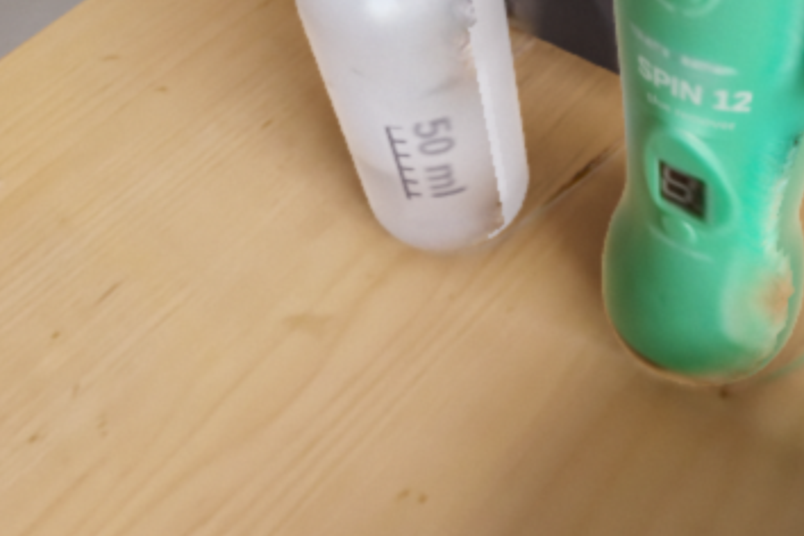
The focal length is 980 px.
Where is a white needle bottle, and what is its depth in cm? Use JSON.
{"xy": [394, 17], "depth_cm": 15.5}
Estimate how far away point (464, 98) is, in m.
0.173
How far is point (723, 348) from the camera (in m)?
0.170
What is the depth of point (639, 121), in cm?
13.9
